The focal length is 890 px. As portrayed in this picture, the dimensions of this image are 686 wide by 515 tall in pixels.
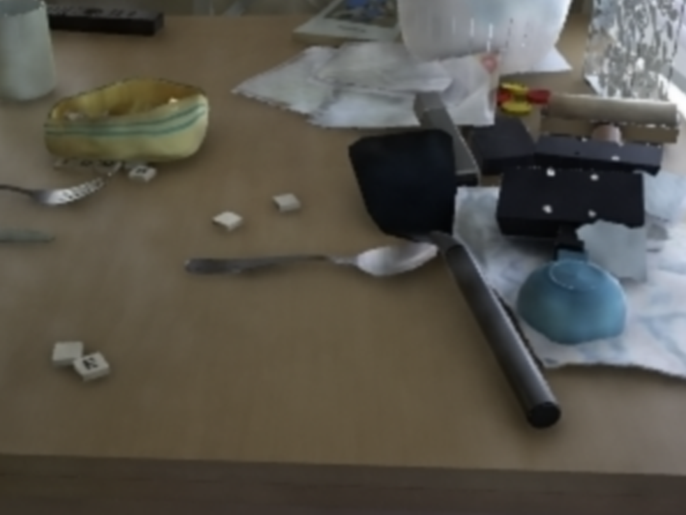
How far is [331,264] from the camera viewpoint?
0.701m

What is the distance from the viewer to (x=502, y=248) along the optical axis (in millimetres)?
707

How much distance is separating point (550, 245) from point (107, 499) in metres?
0.385

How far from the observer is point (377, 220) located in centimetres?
74.8

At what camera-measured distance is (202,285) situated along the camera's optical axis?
2.200 ft

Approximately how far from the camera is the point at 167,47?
3.804 feet

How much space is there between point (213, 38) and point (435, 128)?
48.4 centimetres

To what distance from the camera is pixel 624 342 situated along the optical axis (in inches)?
24.26

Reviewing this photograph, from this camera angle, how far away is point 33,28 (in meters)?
0.958

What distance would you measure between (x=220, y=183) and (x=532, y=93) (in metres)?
0.392

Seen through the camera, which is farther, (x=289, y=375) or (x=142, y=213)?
(x=142, y=213)

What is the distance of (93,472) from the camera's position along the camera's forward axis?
1.694 ft

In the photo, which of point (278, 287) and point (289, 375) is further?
point (278, 287)

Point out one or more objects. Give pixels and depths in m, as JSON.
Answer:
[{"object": "black spatula", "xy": [391, 181], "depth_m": 0.772}]

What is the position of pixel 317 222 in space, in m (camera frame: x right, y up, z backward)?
(-0.022, 0.029, -0.759)

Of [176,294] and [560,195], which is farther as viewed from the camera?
[560,195]

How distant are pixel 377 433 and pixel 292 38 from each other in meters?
0.755

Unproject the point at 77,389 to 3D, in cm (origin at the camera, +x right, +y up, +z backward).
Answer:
(-17.1, -8.5, -56.1)
